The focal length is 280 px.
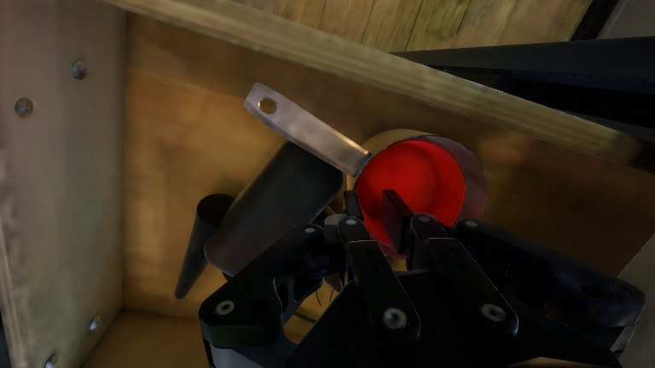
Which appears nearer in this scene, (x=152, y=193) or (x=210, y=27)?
(x=210, y=27)

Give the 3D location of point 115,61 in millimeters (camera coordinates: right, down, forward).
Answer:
(-124, -71, 166)

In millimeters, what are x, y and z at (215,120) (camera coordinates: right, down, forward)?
(-76, -43, 193)

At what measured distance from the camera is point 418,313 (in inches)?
3.15

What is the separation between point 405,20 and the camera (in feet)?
2.793

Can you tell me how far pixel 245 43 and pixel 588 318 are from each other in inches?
5.36

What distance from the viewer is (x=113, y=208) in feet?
0.663

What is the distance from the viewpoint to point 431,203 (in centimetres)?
21.2

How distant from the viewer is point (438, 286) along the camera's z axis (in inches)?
3.56

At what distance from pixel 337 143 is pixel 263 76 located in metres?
0.070

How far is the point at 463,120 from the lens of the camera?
203 mm

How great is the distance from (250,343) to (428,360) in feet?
0.150

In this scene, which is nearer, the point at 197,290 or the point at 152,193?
the point at 152,193

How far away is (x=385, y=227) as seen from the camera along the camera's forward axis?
163 mm

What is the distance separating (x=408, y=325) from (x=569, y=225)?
0.850 ft

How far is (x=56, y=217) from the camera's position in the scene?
0.489ft

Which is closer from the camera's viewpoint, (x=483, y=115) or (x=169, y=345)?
(x=483, y=115)
